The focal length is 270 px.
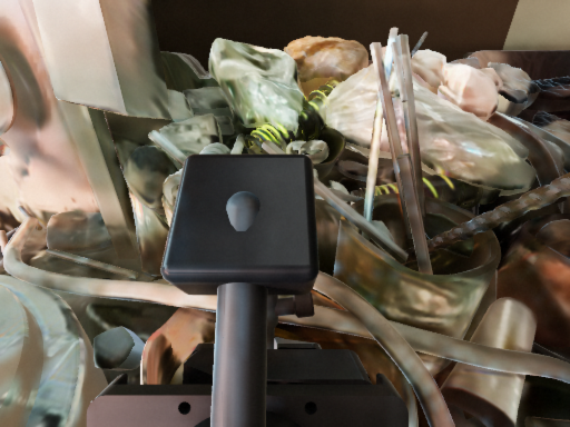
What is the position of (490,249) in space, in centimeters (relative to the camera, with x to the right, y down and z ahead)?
(19.1, 3.4, 25.4)

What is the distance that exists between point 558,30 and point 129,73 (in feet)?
3.489

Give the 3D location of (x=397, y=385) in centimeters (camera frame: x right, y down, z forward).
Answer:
(8.6, 13.1, 20.7)

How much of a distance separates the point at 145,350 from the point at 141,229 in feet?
0.892

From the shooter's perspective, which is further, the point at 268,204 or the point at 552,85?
the point at 552,85

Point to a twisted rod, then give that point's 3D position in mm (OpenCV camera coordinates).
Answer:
(531, 202), at (194, -8, 215)

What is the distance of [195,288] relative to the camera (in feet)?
0.251

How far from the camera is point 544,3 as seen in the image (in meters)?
0.757

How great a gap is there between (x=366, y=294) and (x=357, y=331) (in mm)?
58

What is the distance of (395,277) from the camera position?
8.85 inches

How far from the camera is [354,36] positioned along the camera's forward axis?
2.439 ft

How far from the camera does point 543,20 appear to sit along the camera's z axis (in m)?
0.764

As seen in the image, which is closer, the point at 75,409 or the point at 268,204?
the point at 268,204

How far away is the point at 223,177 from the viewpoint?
0.082m

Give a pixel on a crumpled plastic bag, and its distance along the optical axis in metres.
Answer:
[244, 66], 0.355 metres

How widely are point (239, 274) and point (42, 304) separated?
1.090ft

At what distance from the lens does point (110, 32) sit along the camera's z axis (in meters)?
0.275

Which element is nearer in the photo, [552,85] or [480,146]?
[480,146]

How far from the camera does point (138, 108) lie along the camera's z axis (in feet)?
1.045
